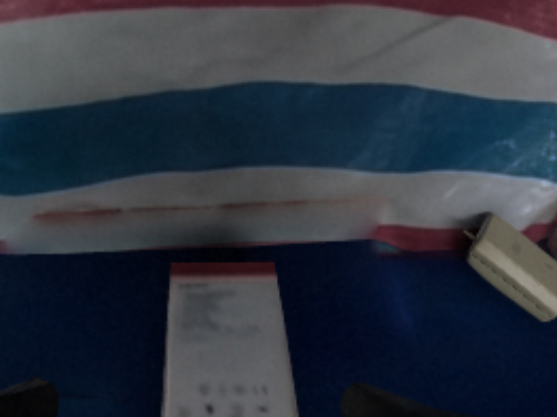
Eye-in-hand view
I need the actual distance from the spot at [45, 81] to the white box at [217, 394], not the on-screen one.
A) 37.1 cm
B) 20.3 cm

B

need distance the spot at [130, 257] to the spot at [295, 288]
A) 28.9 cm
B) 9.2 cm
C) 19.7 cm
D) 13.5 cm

D

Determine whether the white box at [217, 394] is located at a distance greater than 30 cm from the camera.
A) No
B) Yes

A

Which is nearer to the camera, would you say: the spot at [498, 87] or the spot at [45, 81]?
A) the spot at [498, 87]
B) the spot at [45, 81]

B

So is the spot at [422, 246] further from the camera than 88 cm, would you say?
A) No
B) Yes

A

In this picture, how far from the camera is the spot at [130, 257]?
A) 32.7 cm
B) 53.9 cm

A

